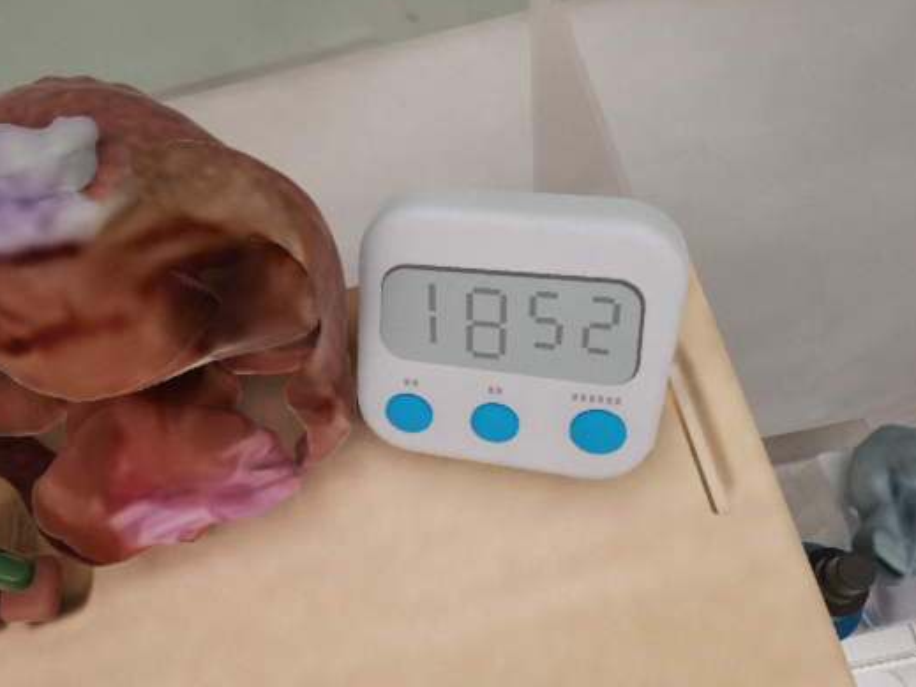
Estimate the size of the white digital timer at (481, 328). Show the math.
Real size ≈ 5.9 cm
Edge pixels: (358, 319), (675, 343)
Size in pixels = √((675 - 358)² + (343 - 319)²) = 318 px
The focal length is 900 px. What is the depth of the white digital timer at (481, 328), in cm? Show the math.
Depth = focal length × real size / size in pixels = 900 × 5.9 / 318 = 16.7 cm
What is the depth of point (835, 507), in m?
0.349
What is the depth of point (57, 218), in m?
0.126
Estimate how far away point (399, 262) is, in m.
0.163
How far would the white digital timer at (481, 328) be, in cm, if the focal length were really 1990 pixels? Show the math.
Depth = focal length × real size / size in pixels = 1990 × 5.9 / 318 = 36.9 cm
